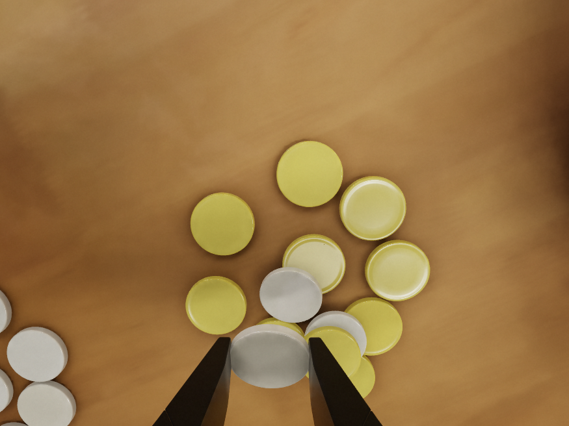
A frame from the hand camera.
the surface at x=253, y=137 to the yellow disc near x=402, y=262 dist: 86mm
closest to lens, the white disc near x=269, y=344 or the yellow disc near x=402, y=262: the white disc
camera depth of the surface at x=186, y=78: 151mm
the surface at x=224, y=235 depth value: 162mm
